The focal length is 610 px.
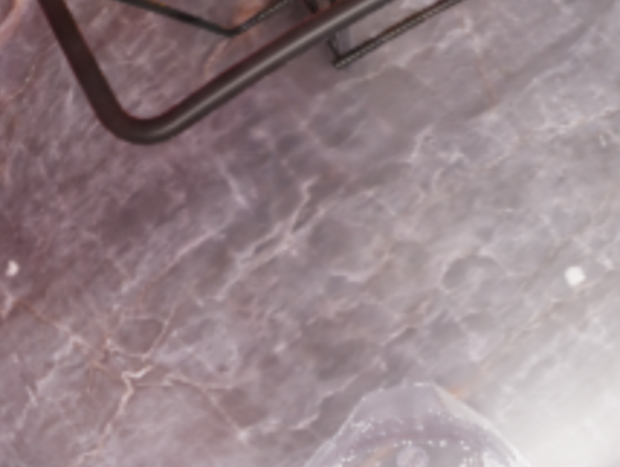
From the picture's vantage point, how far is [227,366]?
0.775 feet

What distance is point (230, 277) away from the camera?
9.29 inches

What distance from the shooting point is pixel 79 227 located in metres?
0.245

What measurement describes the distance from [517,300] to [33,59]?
8.98 inches

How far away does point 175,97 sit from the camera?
23.9 cm

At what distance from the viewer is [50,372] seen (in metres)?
0.248

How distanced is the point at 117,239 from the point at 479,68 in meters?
0.157

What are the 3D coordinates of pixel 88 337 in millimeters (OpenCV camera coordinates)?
(-94, 42, 245)

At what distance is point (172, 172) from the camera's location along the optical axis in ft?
0.785

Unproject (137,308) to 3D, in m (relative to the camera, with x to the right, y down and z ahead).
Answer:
(-0.070, 0.029, 0.242)

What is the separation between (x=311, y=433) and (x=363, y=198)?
0.307 feet

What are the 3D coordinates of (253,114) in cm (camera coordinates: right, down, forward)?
(-2.2, -4.6, 23.5)

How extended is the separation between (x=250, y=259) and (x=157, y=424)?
80 millimetres

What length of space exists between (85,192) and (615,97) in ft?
0.708

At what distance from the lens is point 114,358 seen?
0.243m

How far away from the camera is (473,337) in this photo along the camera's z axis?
0.223 m

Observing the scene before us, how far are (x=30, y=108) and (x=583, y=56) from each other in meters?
0.230

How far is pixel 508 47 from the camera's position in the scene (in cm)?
22.1
